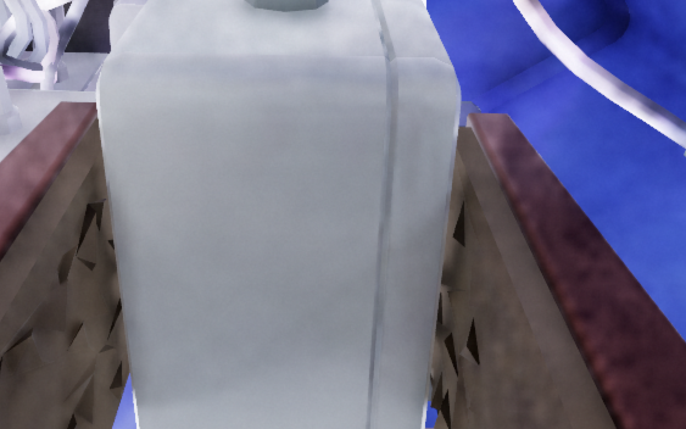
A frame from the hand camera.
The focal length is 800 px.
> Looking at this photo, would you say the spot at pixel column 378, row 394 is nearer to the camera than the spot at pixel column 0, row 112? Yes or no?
yes
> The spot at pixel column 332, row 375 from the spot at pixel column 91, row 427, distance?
around 1.9 cm
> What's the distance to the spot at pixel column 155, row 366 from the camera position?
around 6.4 cm
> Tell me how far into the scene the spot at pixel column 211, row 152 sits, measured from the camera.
around 5.5 cm
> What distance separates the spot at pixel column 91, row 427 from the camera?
around 5.7 cm
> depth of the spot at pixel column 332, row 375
around 6.5 cm
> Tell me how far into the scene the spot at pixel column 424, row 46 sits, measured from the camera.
around 5.7 cm
